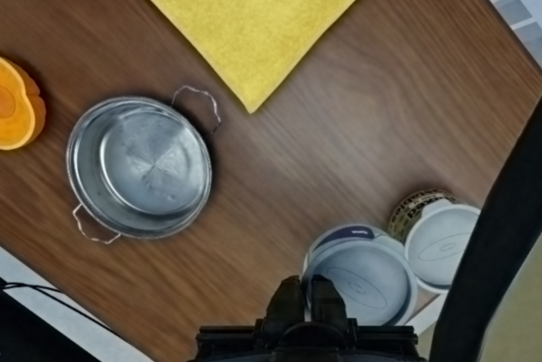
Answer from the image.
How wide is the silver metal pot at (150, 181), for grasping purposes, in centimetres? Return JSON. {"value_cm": 9.8}
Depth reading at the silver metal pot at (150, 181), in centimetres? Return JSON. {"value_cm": 29.6}
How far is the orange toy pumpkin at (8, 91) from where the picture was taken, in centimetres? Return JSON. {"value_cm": 25.0}
